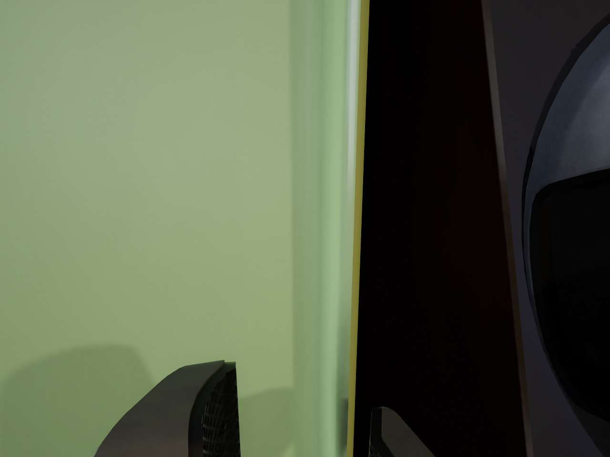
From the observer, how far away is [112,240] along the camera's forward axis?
0.177m

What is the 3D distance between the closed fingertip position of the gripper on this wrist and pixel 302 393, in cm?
2.7

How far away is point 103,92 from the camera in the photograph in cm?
15.9

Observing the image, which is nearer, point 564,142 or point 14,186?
point 14,186

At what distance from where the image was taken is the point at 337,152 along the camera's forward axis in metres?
0.128

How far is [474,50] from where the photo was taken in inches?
4.74

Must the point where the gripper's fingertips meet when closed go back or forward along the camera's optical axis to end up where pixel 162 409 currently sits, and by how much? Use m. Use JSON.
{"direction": "back", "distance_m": 0.043}

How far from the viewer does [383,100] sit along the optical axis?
0.432ft

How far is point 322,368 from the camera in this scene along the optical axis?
0.159 metres

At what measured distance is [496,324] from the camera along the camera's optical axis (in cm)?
13.9

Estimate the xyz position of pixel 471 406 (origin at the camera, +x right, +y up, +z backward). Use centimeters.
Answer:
(4.6, -4.9, -15.0)

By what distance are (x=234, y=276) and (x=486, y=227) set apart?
0.074 meters

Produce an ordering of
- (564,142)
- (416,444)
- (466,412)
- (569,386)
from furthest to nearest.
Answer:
(569,386)
(564,142)
(466,412)
(416,444)

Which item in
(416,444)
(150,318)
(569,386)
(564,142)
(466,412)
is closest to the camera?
(416,444)

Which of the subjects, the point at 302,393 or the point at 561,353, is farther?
the point at 561,353

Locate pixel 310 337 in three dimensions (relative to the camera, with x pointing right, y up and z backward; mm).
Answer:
(1, -32, -159)

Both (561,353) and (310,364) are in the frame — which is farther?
(561,353)

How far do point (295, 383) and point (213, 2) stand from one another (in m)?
0.112

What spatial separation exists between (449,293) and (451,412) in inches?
1.46

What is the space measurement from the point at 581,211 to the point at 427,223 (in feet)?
1.788

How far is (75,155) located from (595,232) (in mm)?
592

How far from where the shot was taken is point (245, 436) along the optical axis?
0.183 meters

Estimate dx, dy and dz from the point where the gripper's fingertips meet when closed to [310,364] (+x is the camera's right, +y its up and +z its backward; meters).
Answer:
(0.002, 0.009, -0.022)

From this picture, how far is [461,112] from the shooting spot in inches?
4.96

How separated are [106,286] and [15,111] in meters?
0.064

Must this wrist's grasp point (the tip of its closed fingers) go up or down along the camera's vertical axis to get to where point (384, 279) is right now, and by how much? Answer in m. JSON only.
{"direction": "up", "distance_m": 0.036}

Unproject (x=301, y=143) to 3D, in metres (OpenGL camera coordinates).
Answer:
(-0.001, 0.022, -0.140)
